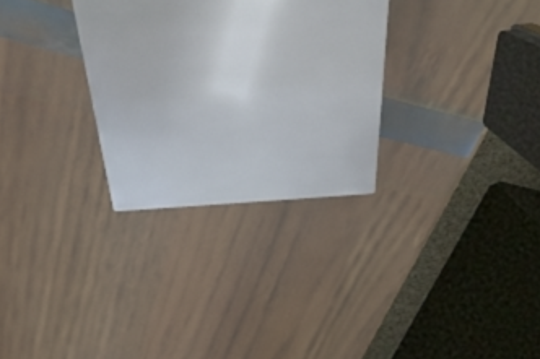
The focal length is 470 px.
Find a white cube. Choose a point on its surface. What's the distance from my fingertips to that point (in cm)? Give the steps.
Where the fingertips would meet: at (236, 95), depth ≈ 8.8 cm
White cube: at (235, 103), depth ≈ 10.5 cm
Forward = object depth − fingertip depth = 10.5 − 8.8 = 1.7 cm
Right of the fingertips ≈ 0.0 cm
Down from the fingertips ≈ 0.1 cm
Distance = √(forward² + right² + down²) = √(1.7² + 0.0² + 0.1²) = 1.7 cm
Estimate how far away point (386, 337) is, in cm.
145.3
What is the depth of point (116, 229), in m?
0.20
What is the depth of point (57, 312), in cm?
21.5
